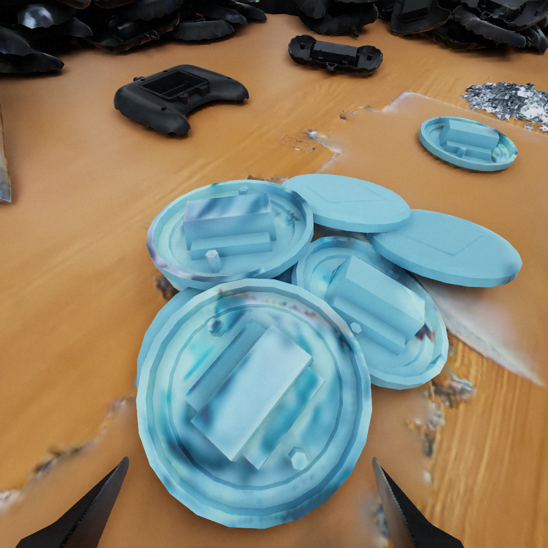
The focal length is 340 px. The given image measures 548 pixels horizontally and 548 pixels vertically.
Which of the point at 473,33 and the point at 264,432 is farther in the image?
the point at 473,33

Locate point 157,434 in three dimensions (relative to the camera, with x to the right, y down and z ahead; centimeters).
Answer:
(-4.4, 6.1, 12.8)

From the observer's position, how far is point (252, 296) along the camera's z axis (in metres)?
0.147

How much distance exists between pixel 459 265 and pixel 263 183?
0.120m

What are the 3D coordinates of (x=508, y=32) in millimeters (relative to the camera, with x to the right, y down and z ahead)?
(337, -348, 485)

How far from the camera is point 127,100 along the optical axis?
0.301 metres

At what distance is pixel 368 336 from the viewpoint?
0.164 meters

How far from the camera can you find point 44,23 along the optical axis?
345 mm

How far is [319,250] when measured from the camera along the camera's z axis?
190 millimetres

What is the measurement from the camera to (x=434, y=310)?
7.42 inches

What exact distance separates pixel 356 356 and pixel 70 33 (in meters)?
0.475

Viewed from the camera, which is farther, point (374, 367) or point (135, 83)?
point (135, 83)

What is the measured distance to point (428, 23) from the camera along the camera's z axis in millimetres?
531

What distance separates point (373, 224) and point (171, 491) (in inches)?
6.36

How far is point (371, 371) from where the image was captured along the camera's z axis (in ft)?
0.469

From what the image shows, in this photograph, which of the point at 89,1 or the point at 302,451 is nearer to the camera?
the point at 302,451

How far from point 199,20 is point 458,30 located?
39.8 centimetres

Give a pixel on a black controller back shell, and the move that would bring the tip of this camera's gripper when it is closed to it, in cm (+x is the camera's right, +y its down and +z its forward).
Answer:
(152,106), offset (-9.7, -21.2, 16.8)
